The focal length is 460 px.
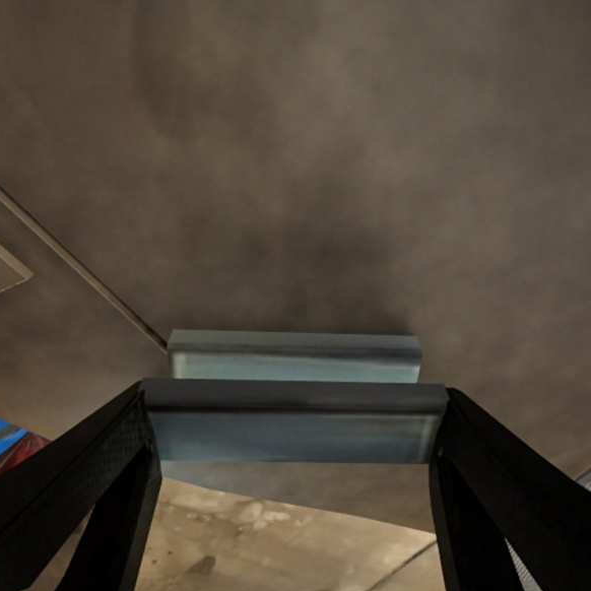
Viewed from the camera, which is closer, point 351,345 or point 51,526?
point 51,526

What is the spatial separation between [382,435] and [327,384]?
15mm

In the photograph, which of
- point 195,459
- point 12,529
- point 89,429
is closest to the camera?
point 12,529

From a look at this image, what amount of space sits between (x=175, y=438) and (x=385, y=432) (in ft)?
0.143

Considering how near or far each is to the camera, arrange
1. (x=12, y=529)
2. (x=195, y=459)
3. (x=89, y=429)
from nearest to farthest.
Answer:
1. (x=12, y=529)
2. (x=89, y=429)
3. (x=195, y=459)

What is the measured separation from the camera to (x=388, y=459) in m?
0.100

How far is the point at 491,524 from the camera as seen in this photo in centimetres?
8.6

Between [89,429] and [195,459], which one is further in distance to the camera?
[195,459]

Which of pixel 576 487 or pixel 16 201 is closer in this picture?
pixel 576 487

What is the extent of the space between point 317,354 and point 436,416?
2.9 cm

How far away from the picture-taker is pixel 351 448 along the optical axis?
0.322ft

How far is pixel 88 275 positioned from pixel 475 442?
0.086m

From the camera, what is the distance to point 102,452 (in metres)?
0.073

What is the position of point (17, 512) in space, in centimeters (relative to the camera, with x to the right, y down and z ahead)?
(-3.3, 2.6, 5.6)

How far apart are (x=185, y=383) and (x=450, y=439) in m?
0.053

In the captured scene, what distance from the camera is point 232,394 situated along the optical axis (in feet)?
0.305

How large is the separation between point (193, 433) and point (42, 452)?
1.25 inches

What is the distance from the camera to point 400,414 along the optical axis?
93 millimetres

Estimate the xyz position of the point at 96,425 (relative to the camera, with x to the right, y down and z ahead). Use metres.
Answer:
(-0.033, 0.022, 0.078)

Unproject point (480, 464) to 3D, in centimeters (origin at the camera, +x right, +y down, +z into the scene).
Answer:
(3.0, 2.7, 7.4)

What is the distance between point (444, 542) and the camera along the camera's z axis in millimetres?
88

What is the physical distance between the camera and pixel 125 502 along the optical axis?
89 millimetres

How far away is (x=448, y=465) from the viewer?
94mm
